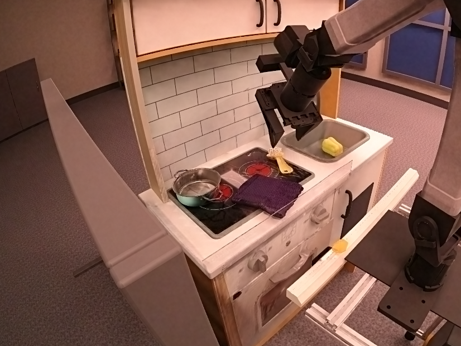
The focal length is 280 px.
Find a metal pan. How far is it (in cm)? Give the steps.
Position in the image: (206, 186)
Edge pixels: (173, 190), (219, 184)
Apparent size = sqrt((219 - 173)**2 + (190 - 184)**2) = 46 px
Real size ~ 9.3 cm
Depth = focal length * real size / apparent size = 280 * 9.3 / 46 = 56.6 cm
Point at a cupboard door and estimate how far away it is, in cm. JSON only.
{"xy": [211, 14], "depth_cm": 45.5}
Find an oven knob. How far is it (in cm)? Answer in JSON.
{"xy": [256, 263], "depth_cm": 49.4}
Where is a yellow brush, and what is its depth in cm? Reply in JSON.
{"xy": [282, 166], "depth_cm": 64.9}
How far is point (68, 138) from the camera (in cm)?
28.3
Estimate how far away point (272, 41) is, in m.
0.668
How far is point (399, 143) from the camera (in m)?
2.172
